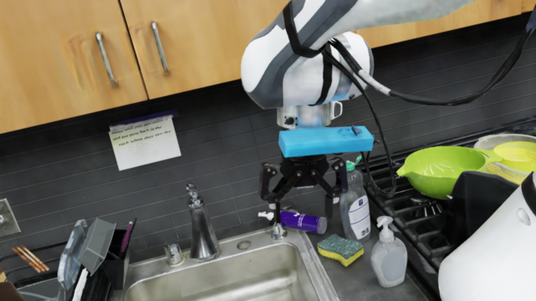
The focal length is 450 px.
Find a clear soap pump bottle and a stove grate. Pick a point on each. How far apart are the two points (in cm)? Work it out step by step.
Clear soap pump bottle: pixel (388, 275), depth ≈ 99.1 cm
Stove grate: pixel (437, 253), depth ≈ 93.2 cm
Difference across the image ≈ 10.7 cm
Depth difference = 99.1 − 93.2 = 5.9 cm
Distance = √(difference across the image² + depth difference²) = √(10.7² + 5.9²) = 12.2 cm
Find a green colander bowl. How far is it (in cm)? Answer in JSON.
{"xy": [431, 172], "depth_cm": 118.4}
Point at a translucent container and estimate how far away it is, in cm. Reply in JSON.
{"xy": [66, 271], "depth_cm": 107.0}
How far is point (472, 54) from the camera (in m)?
1.338
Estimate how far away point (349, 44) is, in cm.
58.3
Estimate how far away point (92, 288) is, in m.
1.012
